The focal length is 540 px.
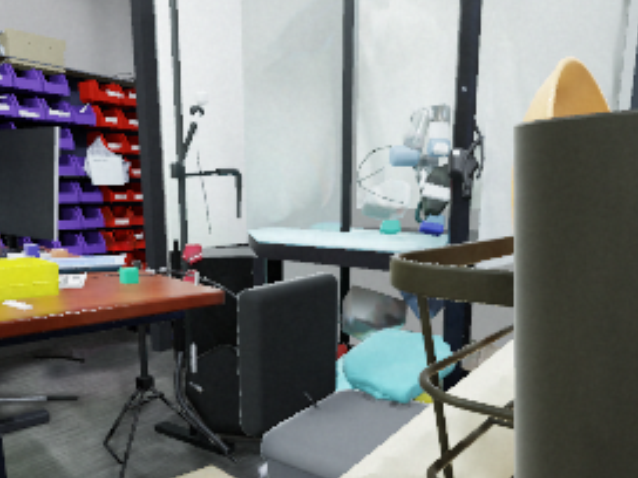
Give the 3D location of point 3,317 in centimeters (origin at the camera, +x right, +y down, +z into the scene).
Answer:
(-56.2, 14.5, 95.0)

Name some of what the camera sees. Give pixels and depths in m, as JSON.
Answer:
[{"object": "black wire dish rack", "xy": [423, 282], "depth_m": 0.154}]

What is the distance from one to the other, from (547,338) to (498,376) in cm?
28.7

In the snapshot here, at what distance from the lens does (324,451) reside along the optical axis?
3.053 feet

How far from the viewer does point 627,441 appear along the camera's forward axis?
7.8 centimetres

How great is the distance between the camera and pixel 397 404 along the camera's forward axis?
115.2 cm

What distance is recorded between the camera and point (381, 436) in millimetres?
987

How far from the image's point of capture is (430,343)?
20.1cm

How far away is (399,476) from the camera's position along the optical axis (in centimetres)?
21.9

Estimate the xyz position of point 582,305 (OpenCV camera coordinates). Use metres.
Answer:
(0.039, 0.010, 0.080)

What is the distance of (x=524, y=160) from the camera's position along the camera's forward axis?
0.089m

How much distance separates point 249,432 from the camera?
1.041 metres
